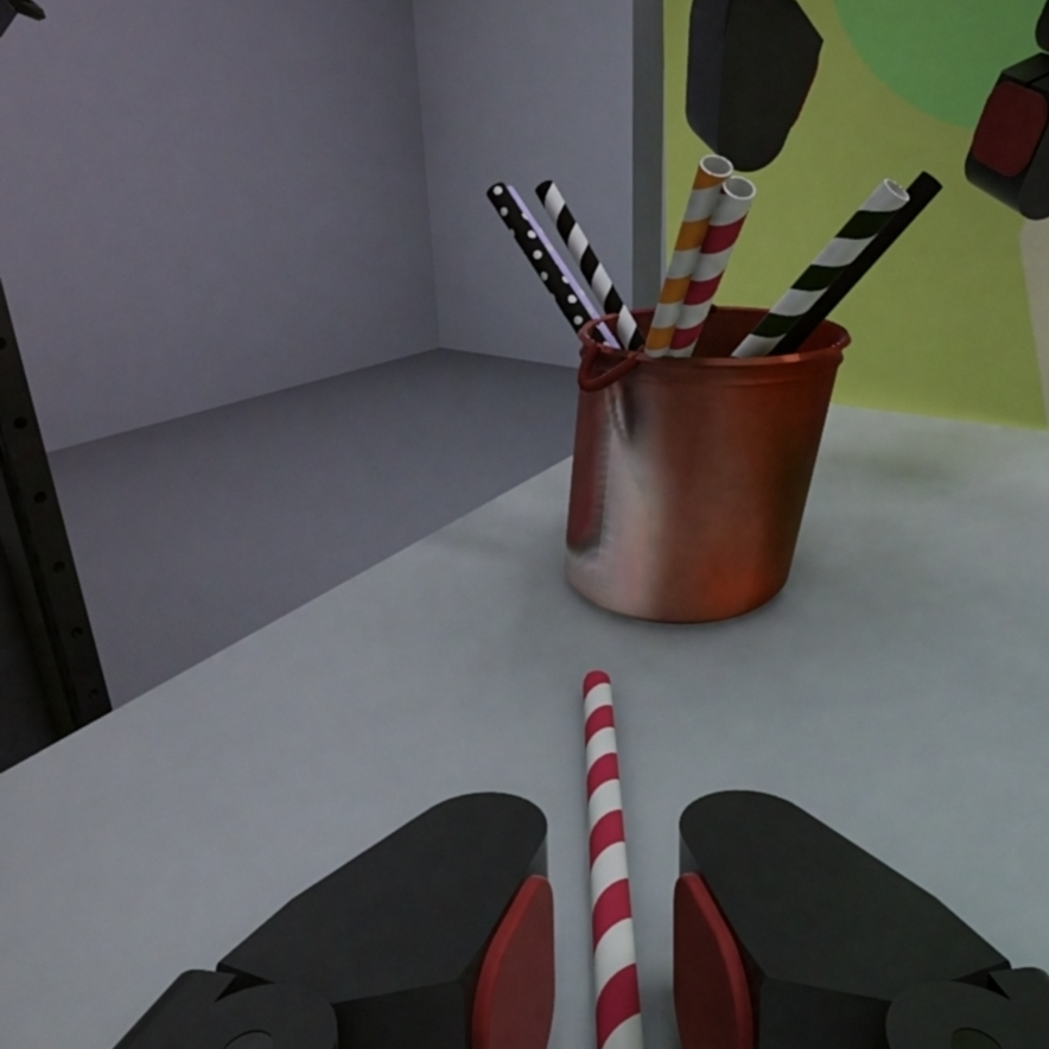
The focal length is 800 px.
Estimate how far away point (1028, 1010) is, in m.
0.10
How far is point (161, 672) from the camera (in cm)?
152.1
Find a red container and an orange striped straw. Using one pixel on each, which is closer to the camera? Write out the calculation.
Red container: at (711, 480), depth ≈ 27.7 cm
Orange striped straw: at (665, 312), depth ≈ 25.0 cm
Comparison: 25.0 < 27.7
Closer to the camera: orange striped straw
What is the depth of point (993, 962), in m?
0.11
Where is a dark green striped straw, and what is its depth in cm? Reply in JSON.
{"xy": [845, 243], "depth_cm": 23.7}
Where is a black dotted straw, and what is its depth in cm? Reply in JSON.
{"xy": [517, 222], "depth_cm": 32.7}
